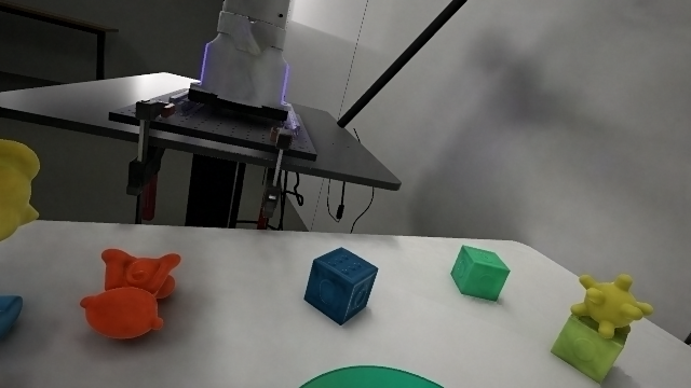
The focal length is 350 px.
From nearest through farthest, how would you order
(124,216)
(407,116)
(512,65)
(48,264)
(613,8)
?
(48,264), (613,8), (512,65), (407,116), (124,216)

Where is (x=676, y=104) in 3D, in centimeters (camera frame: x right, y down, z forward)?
(54.6, -14.9, 57.0)

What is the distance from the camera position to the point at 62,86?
61.6cm

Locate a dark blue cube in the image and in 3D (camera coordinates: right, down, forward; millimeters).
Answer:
(330, 291), at (-16, 104, 369)

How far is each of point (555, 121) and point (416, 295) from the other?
0.548 m

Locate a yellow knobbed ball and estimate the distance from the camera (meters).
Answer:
[611,313], 0.376 meters

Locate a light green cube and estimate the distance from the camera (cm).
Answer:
(598, 357), 38.6 cm

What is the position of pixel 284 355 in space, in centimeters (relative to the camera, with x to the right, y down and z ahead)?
(-5.5, 14.7, 31.4)

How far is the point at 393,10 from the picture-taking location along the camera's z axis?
1.392 meters

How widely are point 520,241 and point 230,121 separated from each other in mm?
685

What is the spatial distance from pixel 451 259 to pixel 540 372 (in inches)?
9.38

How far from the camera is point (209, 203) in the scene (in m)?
0.594

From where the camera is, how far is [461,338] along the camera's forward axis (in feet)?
1.317

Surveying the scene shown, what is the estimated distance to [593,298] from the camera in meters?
0.379

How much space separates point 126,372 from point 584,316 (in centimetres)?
47.8

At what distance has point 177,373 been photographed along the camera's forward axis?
27.1cm

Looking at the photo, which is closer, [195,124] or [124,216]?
[195,124]

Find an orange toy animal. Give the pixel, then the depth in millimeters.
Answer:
(124,303), 277 millimeters

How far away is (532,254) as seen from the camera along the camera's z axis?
728 millimetres

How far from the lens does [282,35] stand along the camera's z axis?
2.014 ft

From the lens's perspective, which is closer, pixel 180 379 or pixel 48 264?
pixel 180 379
